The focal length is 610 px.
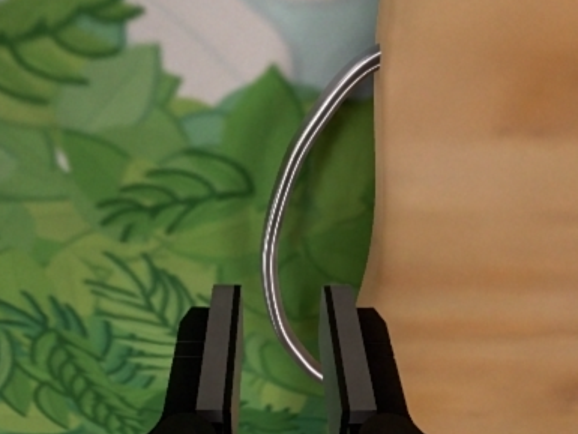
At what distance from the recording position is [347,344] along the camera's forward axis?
0.423 feet

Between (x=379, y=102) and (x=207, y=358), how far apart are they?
6.9 centimetres

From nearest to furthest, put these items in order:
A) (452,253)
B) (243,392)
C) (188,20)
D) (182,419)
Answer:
(182,419)
(188,20)
(452,253)
(243,392)

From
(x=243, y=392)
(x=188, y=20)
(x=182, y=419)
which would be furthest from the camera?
(x=243, y=392)

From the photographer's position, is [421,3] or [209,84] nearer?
[421,3]

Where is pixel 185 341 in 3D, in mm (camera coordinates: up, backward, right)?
(-27, -134, -23)

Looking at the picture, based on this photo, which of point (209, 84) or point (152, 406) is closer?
point (209, 84)

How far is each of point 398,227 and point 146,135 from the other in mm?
69

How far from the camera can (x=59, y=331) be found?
7.79 inches

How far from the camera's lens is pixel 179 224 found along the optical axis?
6.82 inches

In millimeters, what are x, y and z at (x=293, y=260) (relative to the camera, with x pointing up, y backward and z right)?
(-13, -183, 1)

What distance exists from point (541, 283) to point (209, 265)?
9.3cm

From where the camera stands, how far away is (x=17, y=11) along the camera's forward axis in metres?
0.135

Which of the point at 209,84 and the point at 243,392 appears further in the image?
the point at 243,392

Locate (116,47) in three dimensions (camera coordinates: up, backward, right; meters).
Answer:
(0.040, -0.142, -0.041)

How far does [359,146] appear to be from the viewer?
160 mm

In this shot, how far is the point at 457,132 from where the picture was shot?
0.139m

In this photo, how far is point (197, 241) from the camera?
17.7 cm

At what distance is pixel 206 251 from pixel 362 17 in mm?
80

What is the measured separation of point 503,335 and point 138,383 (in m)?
0.123

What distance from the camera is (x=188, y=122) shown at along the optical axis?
0.155 metres

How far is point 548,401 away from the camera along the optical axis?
0.198m

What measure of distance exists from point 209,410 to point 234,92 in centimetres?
7.6
